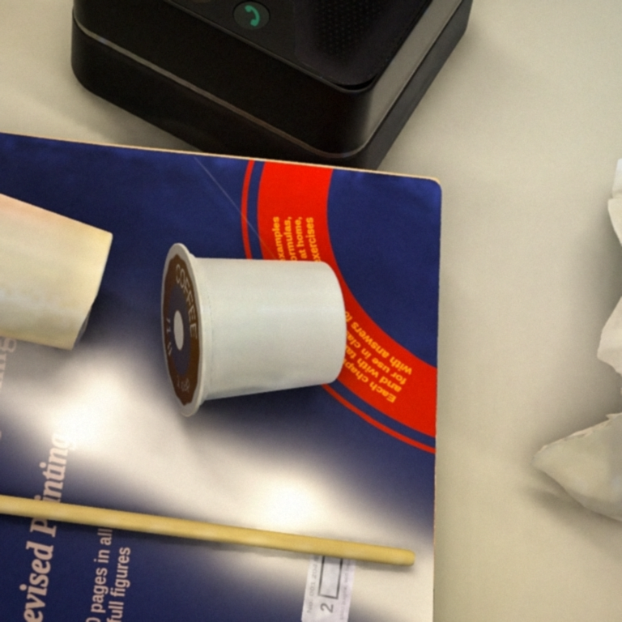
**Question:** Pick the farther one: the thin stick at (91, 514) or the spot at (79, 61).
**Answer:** spot at (79, 61)

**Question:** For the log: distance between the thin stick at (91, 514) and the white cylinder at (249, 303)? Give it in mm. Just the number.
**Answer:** 76

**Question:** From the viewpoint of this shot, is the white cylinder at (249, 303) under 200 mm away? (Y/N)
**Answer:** N

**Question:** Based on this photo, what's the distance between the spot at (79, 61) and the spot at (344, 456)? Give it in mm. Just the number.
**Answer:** 192

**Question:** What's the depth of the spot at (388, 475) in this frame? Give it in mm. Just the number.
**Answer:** 419

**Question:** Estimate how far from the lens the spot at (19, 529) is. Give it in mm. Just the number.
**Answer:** 398

